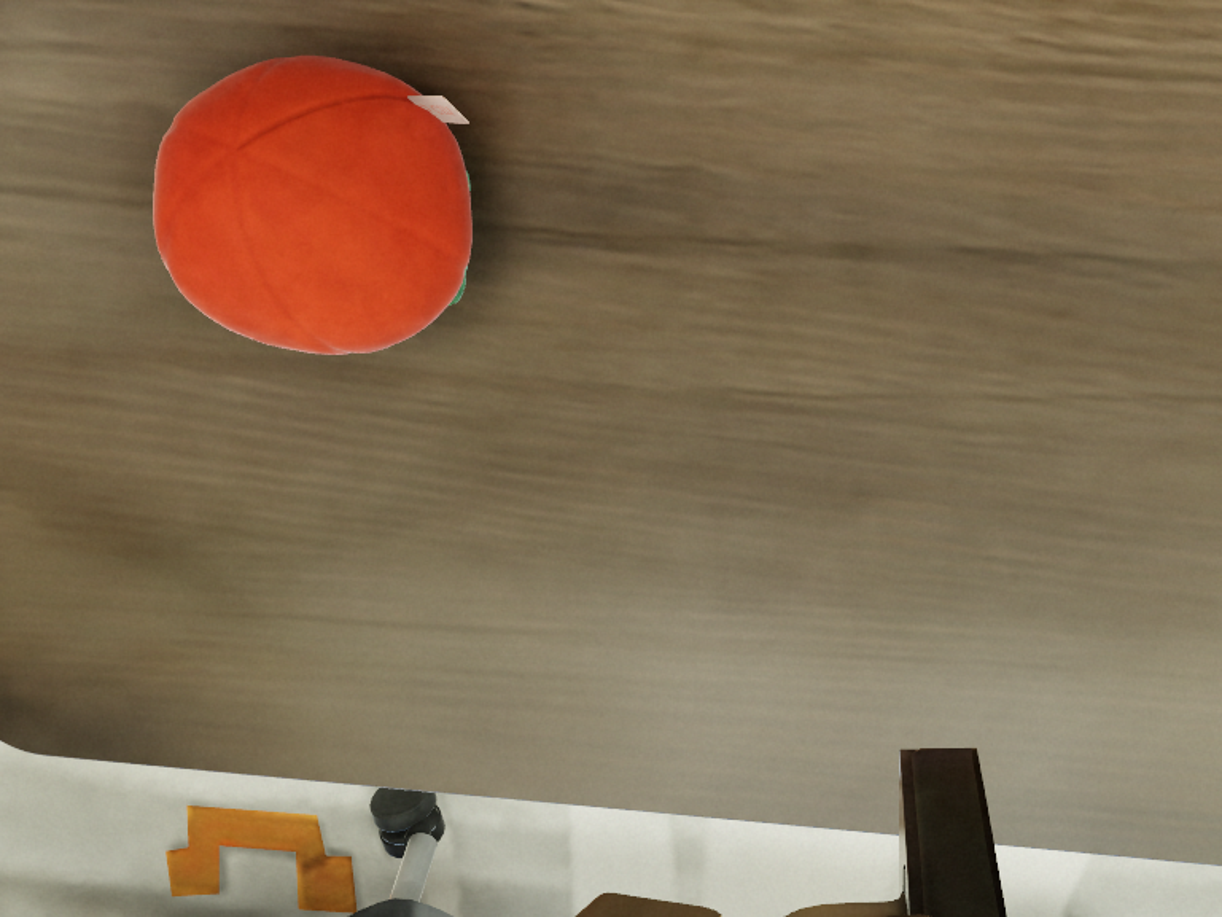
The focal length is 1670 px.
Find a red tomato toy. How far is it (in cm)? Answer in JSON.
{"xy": [293, 182], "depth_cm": 26.9}
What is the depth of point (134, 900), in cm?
143.1
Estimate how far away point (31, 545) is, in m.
0.365
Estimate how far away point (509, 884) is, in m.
1.400
